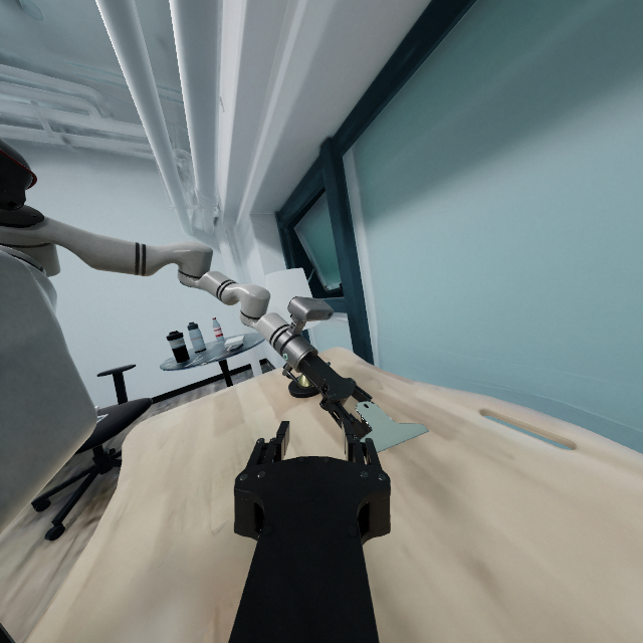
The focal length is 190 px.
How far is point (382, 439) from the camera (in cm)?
25.6
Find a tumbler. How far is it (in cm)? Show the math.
Location: (180, 350)
Endpoints: (172, 330), (183, 361)
Apparent size = √((183 − 172)² + (361 − 330)²) = 33 px
Physical size ≈ 23.2 cm
Distance from the camera = focal length × physical size / apparent size = 190 × 23.2 / 33 = 133.6 cm
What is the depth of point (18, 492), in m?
0.160
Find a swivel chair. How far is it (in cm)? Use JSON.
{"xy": [125, 418], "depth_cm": 134.6}
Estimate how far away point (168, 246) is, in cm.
43.9
